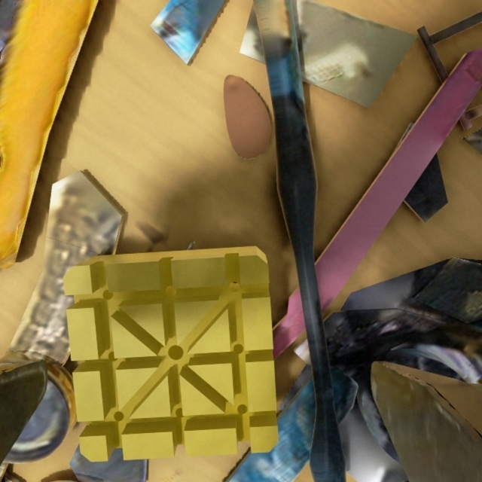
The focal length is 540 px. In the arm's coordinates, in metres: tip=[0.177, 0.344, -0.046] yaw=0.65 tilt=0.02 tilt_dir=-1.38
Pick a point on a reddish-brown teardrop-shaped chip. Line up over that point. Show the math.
Reddish-brown teardrop-shaped chip: at (249, 108)
Where the gripper would land: (217, 332)
Error right in the picture ~ 0.010 m
Error up in the picture ~ 0.066 m
Picture right, in the arm's axes = (cos(yaw), sin(yaw)) = (cos(0.65), sin(0.65)) = (0.796, 0.605)
Picture up, in the arm's axes = (-sin(yaw), cos(yaw)) = (-0.605, 0.796)
Move = error right * picture right + error up * picture up = 0.010 * (0.796, 0.605) + 0.066 * (-0.605, 0.796) = (-0.032, 0.059) m
Goal = tip + move = (0.177, 0.344) + (-0.032, 0.059) = (0.145, 0.403) m
Length of the move = sqrt((-0.032)**2 + 0.059**2) = 0.067 m
Lined up already (within 0.02 m)? 0.067 >= 0.02, so no
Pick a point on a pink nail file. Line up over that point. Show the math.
Pink nail file: at (431, 125)
Where the gripper would land: (217, 332)
Error right in the picture ~ 0.066 m
Error up in the picture ~ 0.059 m
Picture right, in the arm's axes = (cos(yaw), sin(yaw)) = (cos(0.65), sin(0.65)) = (0.796, 0.605)
Picture up, in the arm's axes = (-sin(yaw), cos(yaw)) = (-0.605, 0.796)
Move = error right * picture right + error up * picture up = 0.066 * (0.796, 0.605) + 0.059 * (-0.605, 0.796) = (0.017, 0.087) m
Goal = tip + move = (0.177, 0.344) + (0.017, 0.087) = (0.194, 0.431) m
Length of the move = sqrt(0.017**2 + 0.087**2) = 0.089 m
Lined up already (within 0.02 m)? 0.089 >= 0.02, so no
